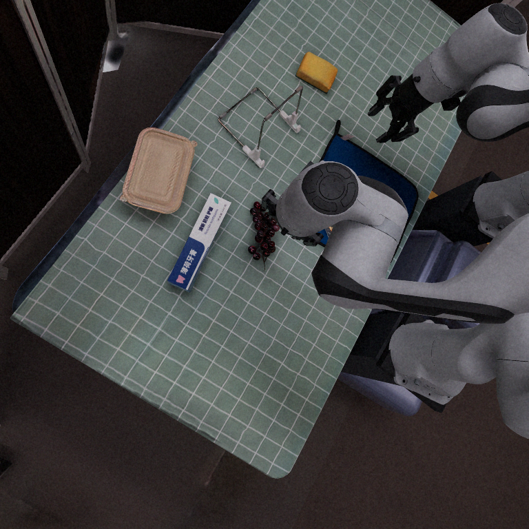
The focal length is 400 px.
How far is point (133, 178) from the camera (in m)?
0.852
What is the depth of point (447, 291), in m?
0.454
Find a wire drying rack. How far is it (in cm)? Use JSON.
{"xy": [255, 156], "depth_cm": 96.5}
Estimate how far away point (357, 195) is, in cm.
50.4
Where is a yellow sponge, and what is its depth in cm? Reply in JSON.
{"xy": [324, 74], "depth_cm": 104.4}
